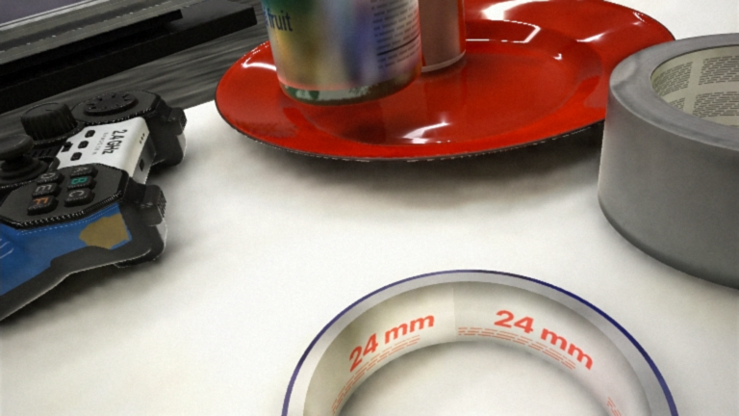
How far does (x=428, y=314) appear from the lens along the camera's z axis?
0.533ft

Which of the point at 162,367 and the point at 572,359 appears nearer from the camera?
the point at 572,359

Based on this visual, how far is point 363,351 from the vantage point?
0.157m

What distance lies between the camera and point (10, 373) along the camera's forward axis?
185 millimetres

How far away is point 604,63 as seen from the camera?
0.303 metres

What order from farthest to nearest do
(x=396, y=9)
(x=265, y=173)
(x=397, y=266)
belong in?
1. (x=265, y=173)
2. (x=396, y=9)
3. (x=397, y=266)

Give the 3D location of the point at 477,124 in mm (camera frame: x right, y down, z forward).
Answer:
(56, -43, 282)

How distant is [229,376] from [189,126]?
211 mm

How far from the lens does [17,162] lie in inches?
8.70

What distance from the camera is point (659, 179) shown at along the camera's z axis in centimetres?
17.2

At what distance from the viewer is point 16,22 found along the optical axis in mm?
442

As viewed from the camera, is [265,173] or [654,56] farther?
[265,173]

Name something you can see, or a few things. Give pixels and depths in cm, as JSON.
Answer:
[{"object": "small tape roll", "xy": [535, 321], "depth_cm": 15.4}]

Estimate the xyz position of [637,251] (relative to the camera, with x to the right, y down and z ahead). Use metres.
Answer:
(0.095, 0.015, 0.192)

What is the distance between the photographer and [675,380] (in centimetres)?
14.8

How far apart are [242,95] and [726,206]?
0.815 feet

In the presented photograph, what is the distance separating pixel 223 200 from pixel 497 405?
163mm

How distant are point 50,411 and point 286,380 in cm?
7.4
